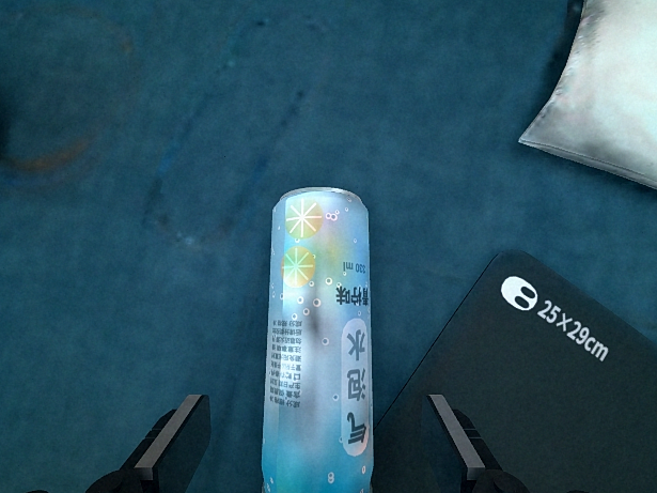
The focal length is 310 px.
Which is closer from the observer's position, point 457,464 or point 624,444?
point 457,464

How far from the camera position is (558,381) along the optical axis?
0.187 m

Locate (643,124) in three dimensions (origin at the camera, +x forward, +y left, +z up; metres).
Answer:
(0.183, -0.185, 0.071)

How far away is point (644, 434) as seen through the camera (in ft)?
0.592

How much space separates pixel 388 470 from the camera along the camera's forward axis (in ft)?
0.584

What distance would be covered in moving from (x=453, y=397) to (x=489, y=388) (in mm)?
23

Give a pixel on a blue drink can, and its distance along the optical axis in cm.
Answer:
(318,465), 13.1 cm

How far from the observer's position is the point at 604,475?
0.176 metres

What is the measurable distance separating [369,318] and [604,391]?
15.4 cm

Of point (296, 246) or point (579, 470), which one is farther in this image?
point (579, 470)

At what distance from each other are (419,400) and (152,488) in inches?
5.68

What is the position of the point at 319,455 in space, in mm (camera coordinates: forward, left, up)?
(131, 4, -88)

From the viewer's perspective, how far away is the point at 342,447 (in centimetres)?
13.4

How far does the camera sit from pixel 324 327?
143 millimetres

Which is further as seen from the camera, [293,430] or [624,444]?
[624,444]

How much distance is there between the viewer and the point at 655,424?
0.182 meters

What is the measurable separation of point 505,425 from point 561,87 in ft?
0.691

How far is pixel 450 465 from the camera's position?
9.6 centimetres
